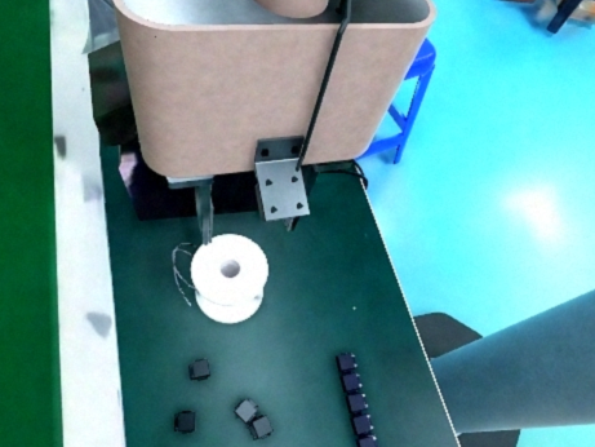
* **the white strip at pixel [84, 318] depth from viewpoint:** 39.9 cm
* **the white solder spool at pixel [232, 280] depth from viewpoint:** 38.0 cm
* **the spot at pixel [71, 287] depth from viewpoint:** 41.1 cm
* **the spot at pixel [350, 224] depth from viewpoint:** 49.9 cm
